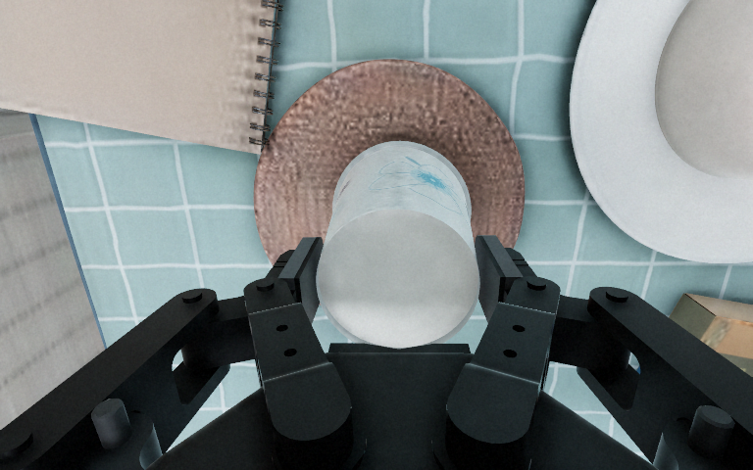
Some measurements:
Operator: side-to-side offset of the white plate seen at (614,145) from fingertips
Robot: 11.3 centimeters right
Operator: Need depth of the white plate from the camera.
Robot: 21.5 centimeters
